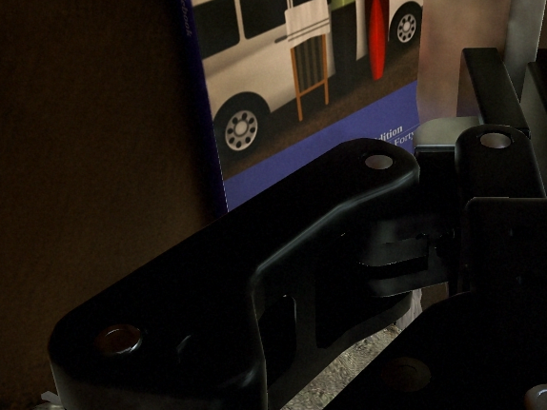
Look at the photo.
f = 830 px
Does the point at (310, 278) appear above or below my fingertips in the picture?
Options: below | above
below
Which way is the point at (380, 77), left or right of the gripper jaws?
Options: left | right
left
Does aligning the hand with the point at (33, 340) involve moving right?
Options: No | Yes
No
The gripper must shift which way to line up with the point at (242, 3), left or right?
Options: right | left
left
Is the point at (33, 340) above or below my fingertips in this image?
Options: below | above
below
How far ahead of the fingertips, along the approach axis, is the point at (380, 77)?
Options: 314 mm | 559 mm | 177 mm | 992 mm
177 mm
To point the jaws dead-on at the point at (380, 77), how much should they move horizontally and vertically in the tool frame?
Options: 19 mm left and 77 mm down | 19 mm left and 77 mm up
19 mm left and 77 mm down
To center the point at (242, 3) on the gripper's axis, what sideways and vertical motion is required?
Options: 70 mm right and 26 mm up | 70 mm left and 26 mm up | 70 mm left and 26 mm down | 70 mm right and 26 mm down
70 mm left and 26 mm down
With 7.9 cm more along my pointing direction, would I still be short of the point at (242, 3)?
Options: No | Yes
Yes
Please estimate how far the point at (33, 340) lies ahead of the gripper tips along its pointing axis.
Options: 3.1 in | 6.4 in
3.1 in
